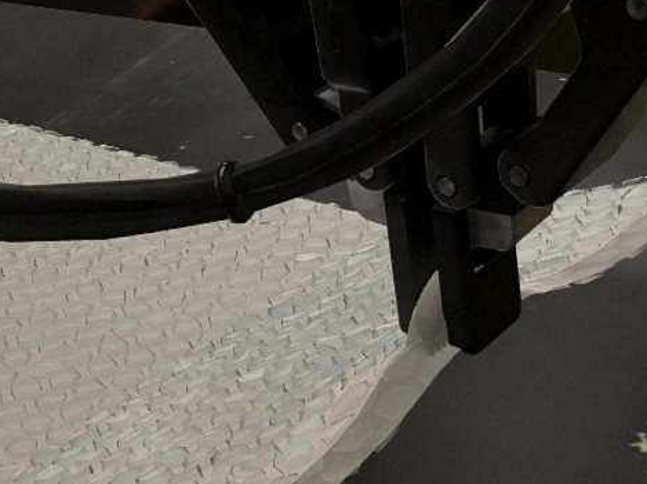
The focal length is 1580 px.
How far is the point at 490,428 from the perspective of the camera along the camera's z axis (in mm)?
427

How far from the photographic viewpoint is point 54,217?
0.847 ft

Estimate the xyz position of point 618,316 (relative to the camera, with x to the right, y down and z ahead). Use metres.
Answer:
(0.087, 0.022, 0.471)

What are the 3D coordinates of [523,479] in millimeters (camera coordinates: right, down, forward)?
(51, 61, 405)

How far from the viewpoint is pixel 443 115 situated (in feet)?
0.802

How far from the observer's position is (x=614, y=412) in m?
0.427

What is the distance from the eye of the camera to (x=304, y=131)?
35.4 centimetres

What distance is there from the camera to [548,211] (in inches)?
13.64

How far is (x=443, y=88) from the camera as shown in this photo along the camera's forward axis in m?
0.238

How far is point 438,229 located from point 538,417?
10.3cm

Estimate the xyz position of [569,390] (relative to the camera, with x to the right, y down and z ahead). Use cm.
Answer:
(6.7, 4.1, 43.9)

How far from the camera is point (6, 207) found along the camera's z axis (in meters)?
0.256

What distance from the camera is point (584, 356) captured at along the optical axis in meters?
0.454
